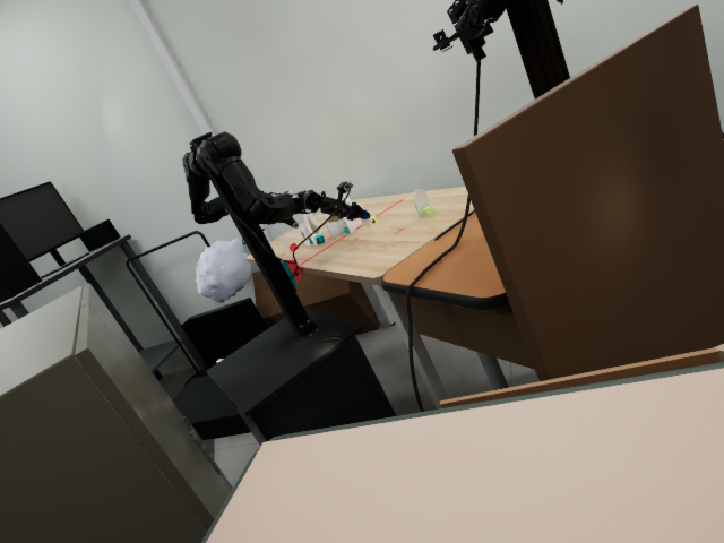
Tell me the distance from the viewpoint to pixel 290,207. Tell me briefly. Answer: It's 1427 mm away.
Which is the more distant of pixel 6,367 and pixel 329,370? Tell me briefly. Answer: Pixel 329,370, it's more distant.
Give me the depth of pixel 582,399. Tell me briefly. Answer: Roughly 516 mm from the viewpoint.
